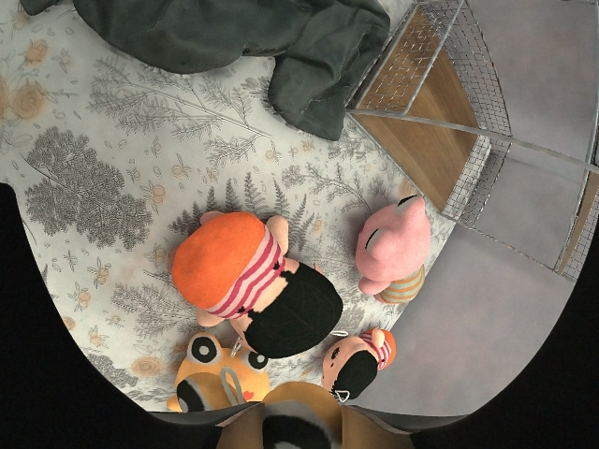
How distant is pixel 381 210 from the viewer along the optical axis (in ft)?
1.134

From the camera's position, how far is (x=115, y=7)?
11.6 centimetres

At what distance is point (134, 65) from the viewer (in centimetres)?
16.3

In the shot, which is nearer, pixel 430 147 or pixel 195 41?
pixel 195 41

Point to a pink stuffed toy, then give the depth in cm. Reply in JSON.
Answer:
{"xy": [378, 257], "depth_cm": 29.7}

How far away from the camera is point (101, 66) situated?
0.149 m

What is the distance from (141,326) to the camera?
255 mm

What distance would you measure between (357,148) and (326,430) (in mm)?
291

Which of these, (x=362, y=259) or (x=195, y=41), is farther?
(x=362, y=259)

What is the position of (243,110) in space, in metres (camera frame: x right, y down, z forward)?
(-0.049, -0.100, 0.228)

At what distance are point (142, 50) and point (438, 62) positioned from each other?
1.181ft

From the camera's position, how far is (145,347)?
266 mm

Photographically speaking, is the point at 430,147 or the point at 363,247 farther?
the point at 430,147

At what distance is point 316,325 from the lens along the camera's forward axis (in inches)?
9.57

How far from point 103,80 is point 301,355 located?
45.6 centimetres

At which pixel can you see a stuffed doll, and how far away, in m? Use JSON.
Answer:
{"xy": [294, 311], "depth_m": 0.238}

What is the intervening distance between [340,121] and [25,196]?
0.304 metres

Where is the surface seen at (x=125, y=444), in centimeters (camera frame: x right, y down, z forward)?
(-1.8, 2.3, 1.8)

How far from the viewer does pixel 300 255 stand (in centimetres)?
33.4
